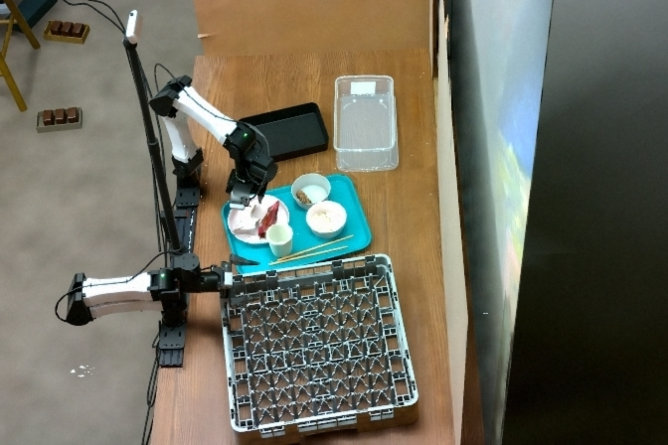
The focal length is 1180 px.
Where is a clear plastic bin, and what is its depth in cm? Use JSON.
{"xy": [359, 115], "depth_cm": 381.1}
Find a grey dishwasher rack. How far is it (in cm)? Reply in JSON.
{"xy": [382, 420], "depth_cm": 309.6}
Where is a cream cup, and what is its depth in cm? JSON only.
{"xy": [276, 239], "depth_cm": 349.1}
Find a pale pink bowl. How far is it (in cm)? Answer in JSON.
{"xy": [327, 207], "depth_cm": 355.3}
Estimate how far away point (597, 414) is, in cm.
265.5
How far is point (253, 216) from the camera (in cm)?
356.4
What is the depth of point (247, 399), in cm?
318.1
